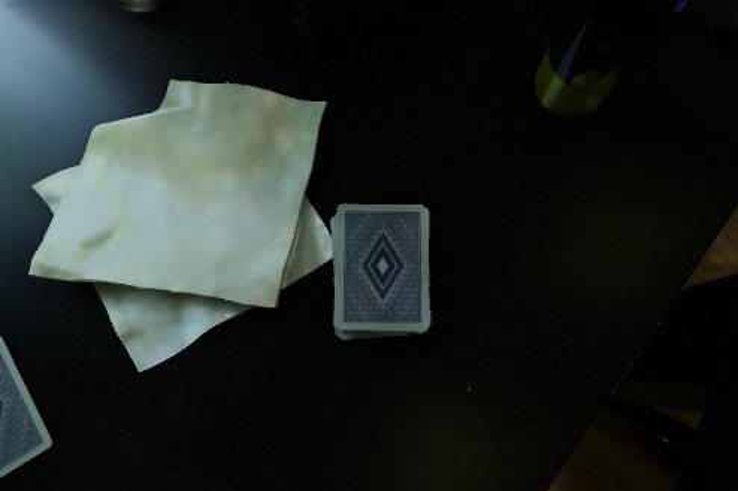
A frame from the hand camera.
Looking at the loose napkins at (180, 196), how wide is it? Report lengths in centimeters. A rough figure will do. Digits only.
17
